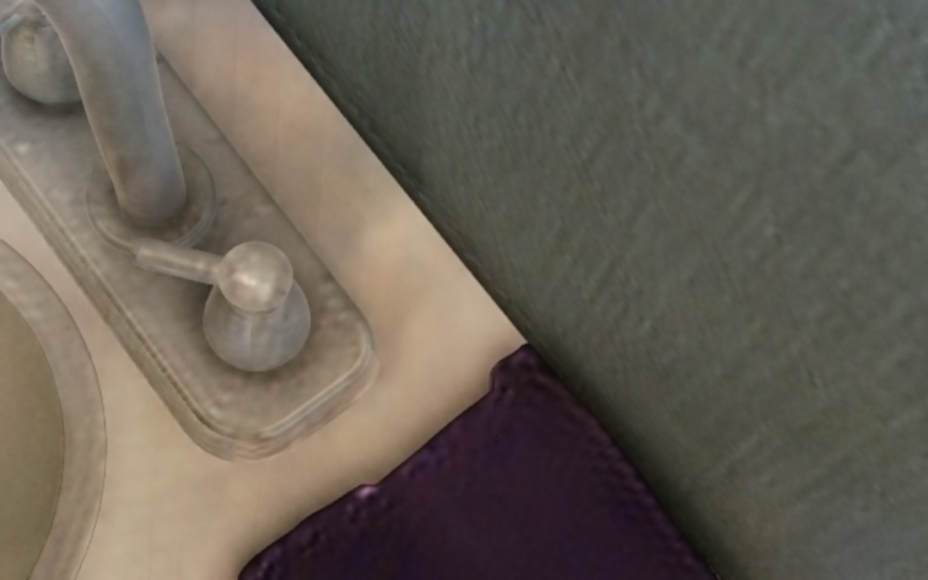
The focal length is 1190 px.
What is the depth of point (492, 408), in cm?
34.7
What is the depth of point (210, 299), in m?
0.317
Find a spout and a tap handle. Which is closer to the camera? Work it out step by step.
Spout: at (119, 80), depth ≈ 25.5 cm
Tap handle: at (248, 322), depth ≈ 30.6 cm
Compare the depths: 25.5 < 30.6
Answer: spout
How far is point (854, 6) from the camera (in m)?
0.177
